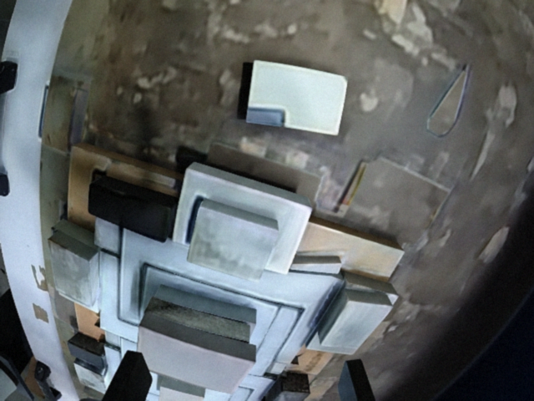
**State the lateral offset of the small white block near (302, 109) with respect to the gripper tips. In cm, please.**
Right: 3.3 cm.

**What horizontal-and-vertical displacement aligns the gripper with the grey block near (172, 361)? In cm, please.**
Left: 5.7 cm, down: 5.9 cm.

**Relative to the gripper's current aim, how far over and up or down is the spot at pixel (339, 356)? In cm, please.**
Right: 9.6 cm, down: 15.8 cm.

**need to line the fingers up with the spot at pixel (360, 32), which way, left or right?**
Right.

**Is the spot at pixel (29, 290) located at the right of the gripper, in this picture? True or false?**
False.

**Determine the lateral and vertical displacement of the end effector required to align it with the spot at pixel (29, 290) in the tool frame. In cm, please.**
Left: 31.9 cm, down: 9.7 cm.

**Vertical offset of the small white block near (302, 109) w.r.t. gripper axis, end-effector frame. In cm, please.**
Up: 10.6 cm.

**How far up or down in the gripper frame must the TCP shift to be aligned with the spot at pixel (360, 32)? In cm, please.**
Up: 16.7 cm.

